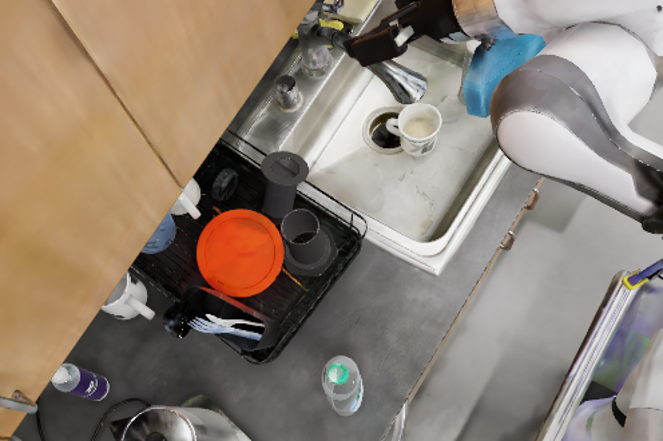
Please tell me the depth of the dark grey flanged cylinder at <281, 205> as seen from the camera. Don't use digits. one hundred twenty-four centimetres
how wide would u say the orange plate at <254, 250> is
Don't use digits. sixteen centimetres
How far is the orange plate at <254, 250> located from the black cap at <223, 189>? Don't use digits. thirteen centimetres
